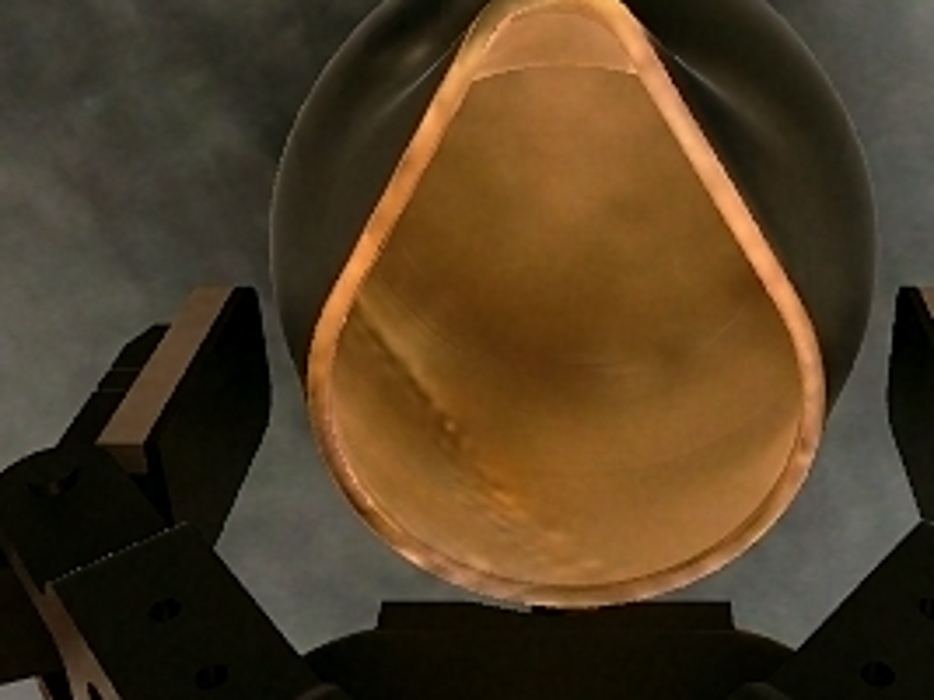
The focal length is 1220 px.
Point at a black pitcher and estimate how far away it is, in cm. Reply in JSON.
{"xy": [561, 176], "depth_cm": 20.4}
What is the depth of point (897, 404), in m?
0.163
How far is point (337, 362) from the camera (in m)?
0.189
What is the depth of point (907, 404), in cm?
15.7
